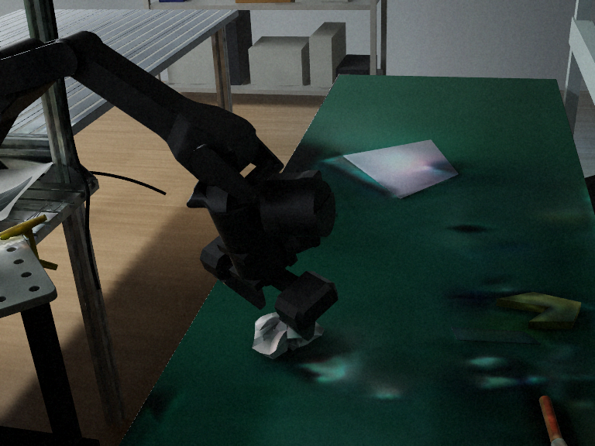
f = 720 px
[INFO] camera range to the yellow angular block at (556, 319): 90.6 centimeters
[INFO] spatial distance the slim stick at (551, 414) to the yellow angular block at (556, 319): 17.9 centimeters
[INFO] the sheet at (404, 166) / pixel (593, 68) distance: 41.4 centimeters
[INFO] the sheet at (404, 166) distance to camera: 136.6 centimeters
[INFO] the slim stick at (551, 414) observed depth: 75.7 centimeters
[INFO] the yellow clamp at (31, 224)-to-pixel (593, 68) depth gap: 28.2 centimeters
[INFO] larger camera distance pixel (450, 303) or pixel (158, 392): pixel (450, 303)
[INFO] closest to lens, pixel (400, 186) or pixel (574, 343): pixel (574, 343)
